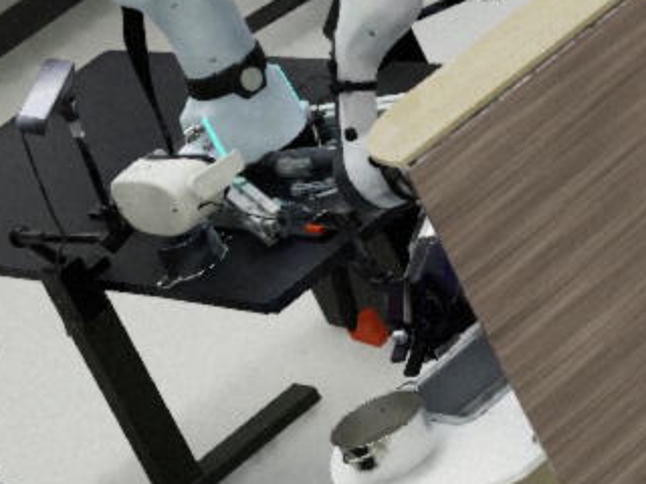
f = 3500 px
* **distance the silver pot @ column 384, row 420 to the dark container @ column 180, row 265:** 0.5 meters
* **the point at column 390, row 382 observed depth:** 6.0 meters
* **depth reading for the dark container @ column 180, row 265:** 4.9 meters
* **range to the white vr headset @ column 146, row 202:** 4.9 meters
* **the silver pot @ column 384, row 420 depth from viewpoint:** 4.5 meters
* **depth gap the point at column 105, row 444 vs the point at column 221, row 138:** 1.3 meters
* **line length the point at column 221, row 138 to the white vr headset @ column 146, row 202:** 0.2 meters
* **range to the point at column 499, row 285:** 4.2 meters
